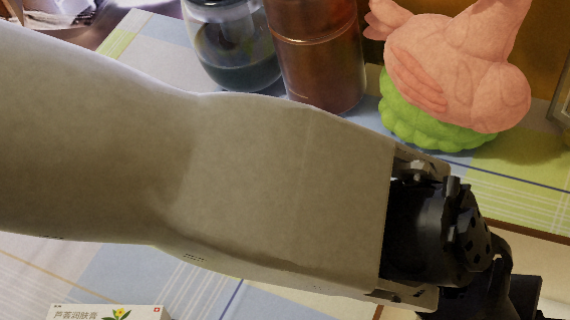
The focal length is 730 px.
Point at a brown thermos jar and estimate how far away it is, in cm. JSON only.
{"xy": [340, 70], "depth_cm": 86.8}
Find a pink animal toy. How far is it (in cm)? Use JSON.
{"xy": [456, 71], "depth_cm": 76.6}
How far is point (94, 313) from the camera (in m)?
0.757
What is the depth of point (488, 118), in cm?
77.2
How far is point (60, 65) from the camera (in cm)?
35.3
